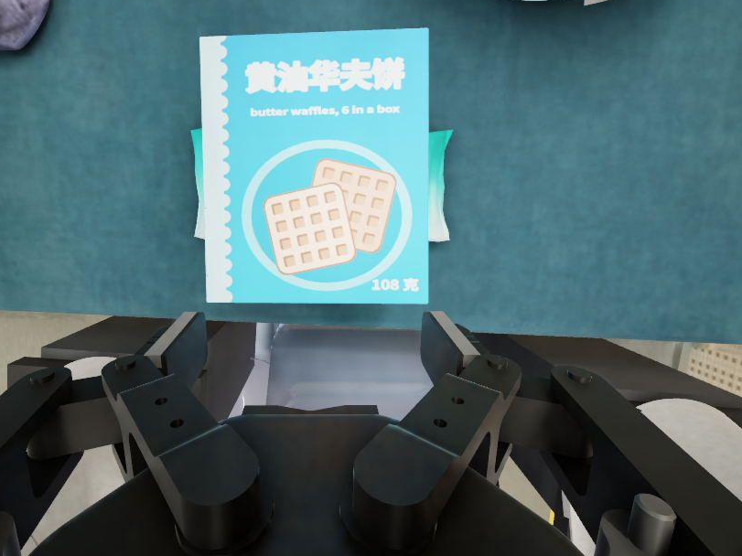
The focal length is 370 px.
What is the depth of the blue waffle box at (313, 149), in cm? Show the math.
True size ≈ 16.2 cm
Edge pixels: (313, 32), (313, 303)
Apparent size = 303 − 32 = 271 px
Distance = focal length × true size ÷ apparent size = 370 × 16.2 ÷ 271 = 22.1 cm
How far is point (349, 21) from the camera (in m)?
0.31
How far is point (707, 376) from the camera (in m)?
0.97
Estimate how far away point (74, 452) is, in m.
0.10
